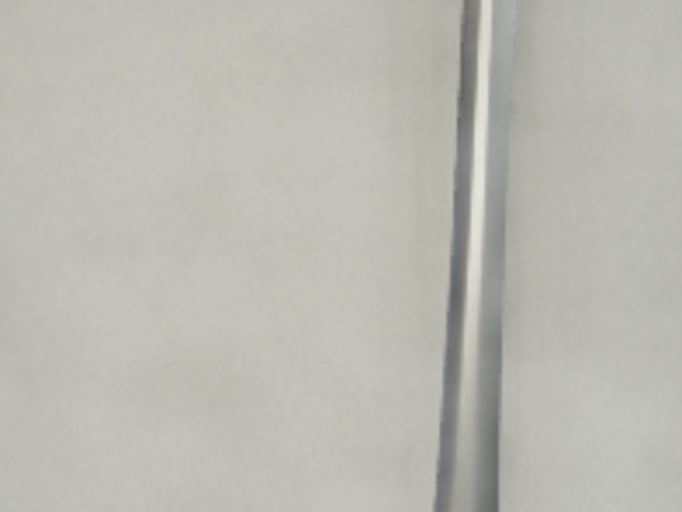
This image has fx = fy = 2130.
Measured from the camera, pixel <43, 271> is 6 inches away.
distance from pixel <257, 36> to pixel <386, 309> is roughly 1 inch
Looking through the camera, pixel <386, 309> is about 6 inches away.
The camera is separated from pixel <257, 36> by 6 inches.
Pixel <465, 337> sits 6 inches from the camera.
